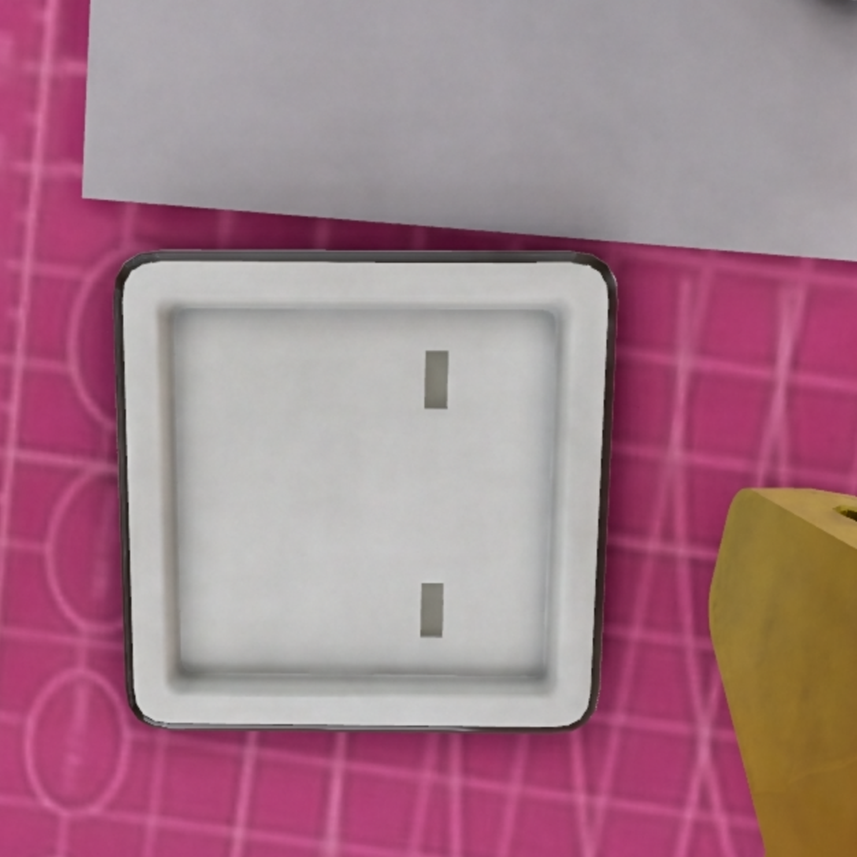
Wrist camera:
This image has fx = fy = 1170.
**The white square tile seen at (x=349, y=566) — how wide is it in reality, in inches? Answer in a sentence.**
To fit around the white square tile seen at (x=349, y=566), the fingers should spread 2.0 inches.

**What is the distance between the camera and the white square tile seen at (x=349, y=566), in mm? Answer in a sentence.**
The estimated depth of the white square tile seen at (x=349, y=566) from the camera is 124 millimetres.

